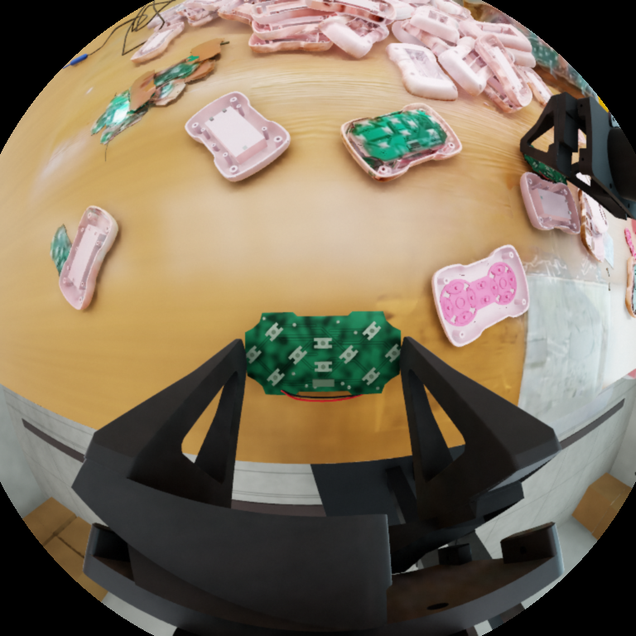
Please determine whether the green circuit board at (306, 353) is closer to the camera than the pale pink top cover at (483, 293). Reply YES or NO.

YES

Where along the depth axis is the grey sheet at (553, 354), counting from the camera, in inches?

~5.8 inches

Which one is more in the foreground, the heaped board at (171, 91) or the spot at (426, 449)?

the spot at (426, 449)

Along the viewing direction, how far away is the pale pink bottom housing at (232, 148), in inches?

~5.3 inches

From where this photo was taken, how far away is the spot at (235, 501), in inches?

~37.2 inches

Tell me how far into the scene the spot at (233, 368) sits, measured from the camera. (in inches)

~3.8 inches

